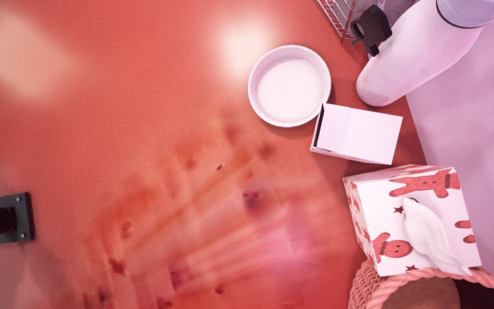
[INFO] object width the round dish: 13.9 centimeters.
[INFO] width of the white carton: 9.1 centimeters.
[INFO] farther of the round dish and the white bottle at (416, 46): The round dish.
